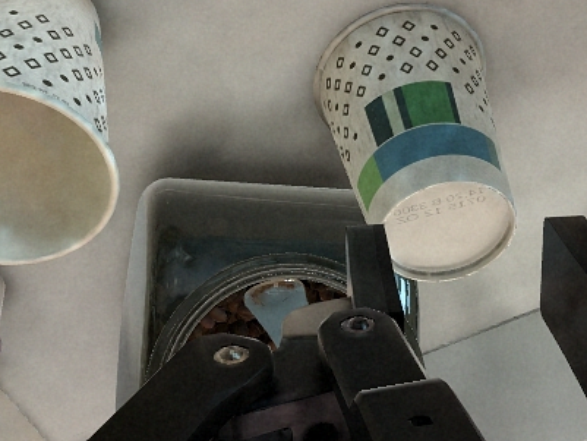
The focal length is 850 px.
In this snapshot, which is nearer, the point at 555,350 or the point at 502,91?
the point at 502,91

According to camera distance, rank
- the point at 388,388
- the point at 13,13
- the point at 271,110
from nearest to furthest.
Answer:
1. the point at 388,388
2. the point at 13,13
3. the point at 271,110

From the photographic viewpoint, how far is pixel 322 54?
0.422m

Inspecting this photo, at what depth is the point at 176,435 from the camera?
0.336ft

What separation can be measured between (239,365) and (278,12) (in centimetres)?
31.4

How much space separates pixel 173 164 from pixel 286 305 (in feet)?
0.414

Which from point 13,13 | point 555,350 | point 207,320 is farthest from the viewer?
point 555,350

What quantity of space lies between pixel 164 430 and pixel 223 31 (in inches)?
12.98

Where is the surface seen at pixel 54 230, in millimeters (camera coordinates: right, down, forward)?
(-98, 4, 353)

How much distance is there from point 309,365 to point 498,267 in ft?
1.443

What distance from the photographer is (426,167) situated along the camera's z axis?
1.127 feet

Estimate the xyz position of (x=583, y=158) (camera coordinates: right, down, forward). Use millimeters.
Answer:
(167, -35, 488)

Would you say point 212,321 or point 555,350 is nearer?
point 212,321

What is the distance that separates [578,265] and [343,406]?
5.6 centimetres

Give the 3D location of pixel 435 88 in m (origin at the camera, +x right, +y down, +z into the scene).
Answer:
(0.062, -0.058, 0.373)

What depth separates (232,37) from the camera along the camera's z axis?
0.414m

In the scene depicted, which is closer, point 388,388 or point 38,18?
point 388,388

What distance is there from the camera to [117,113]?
1.439 ft

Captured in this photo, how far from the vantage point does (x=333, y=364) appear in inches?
4.53

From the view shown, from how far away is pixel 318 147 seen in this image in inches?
18.32

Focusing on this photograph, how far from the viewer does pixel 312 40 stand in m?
0.419

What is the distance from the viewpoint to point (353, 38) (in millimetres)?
410

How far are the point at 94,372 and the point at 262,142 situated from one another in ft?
0.734
